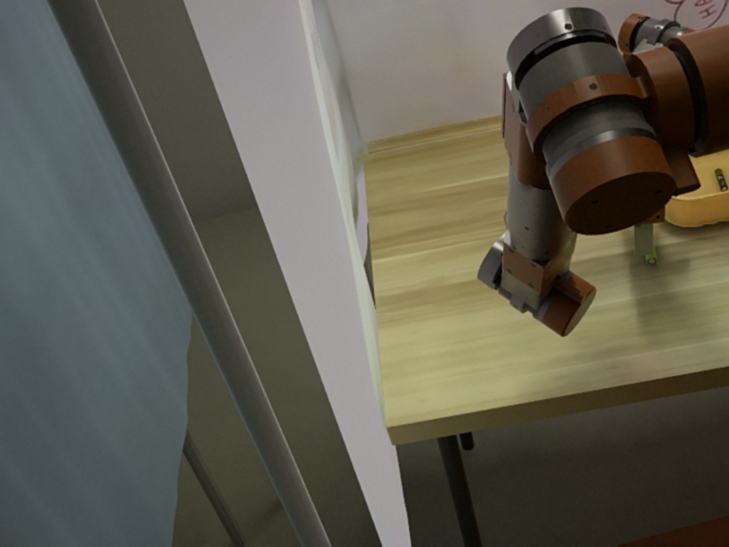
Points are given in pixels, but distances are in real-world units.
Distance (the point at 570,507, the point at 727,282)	0.80 metres
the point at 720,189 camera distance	1.34 metres
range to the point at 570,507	1.86 metres
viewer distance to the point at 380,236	1.43 metres
